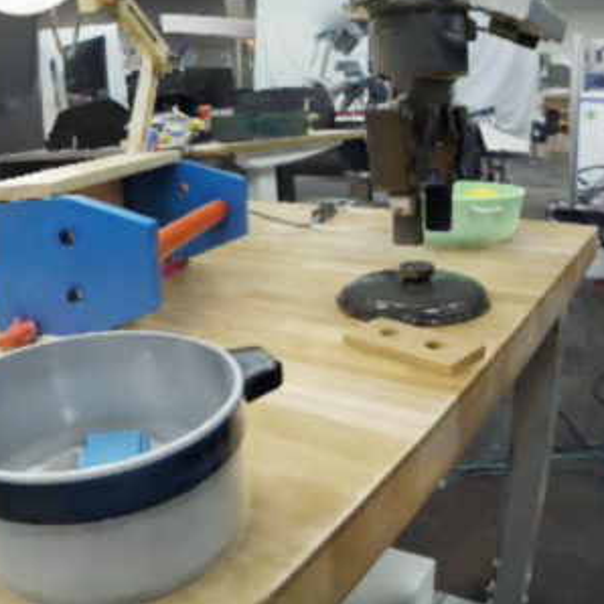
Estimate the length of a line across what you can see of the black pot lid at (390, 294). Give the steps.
Physical span ≈ 12.1 cm
Opposite edges: (336, 294), (490, 294)
Span in pixels = 490 - 336 = 154 px
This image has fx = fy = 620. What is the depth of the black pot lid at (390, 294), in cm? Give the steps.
Depth = focal length * physical span / span in pixels = 620 * 12.1 / 154 = 48.7 cm
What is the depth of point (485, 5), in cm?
35.3
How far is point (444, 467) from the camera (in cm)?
32.7
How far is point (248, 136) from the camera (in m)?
1.547
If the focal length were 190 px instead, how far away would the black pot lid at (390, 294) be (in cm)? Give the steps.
Depth = focal length * physical span / span in pixels = 190 * 12.1 / 154 = 14.9 cm
